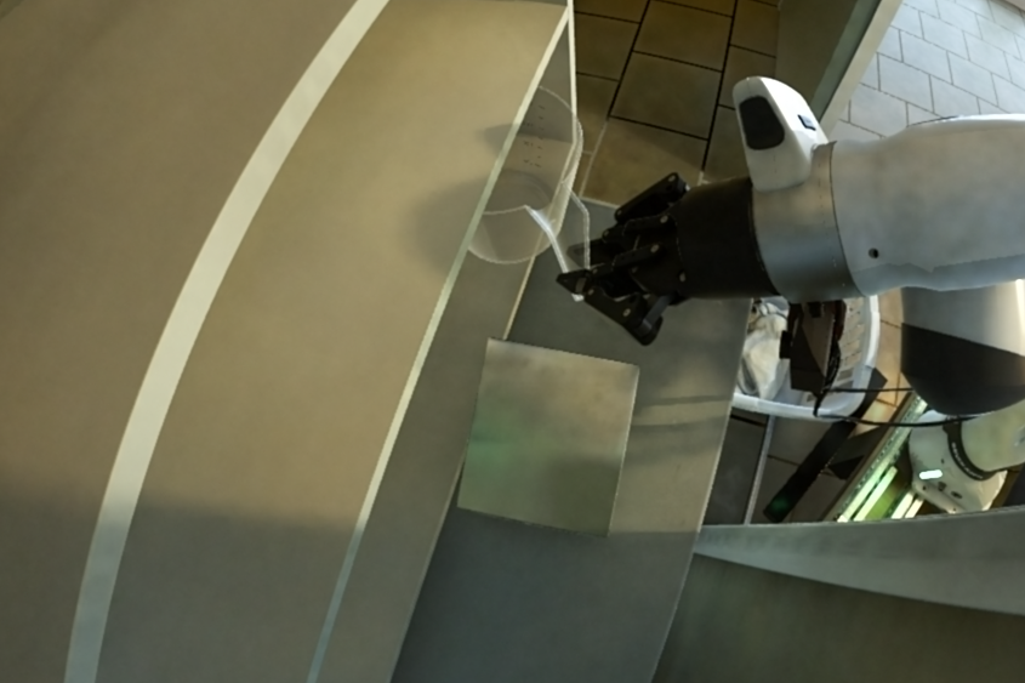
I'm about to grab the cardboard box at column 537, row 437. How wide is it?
10 centimeters or so.

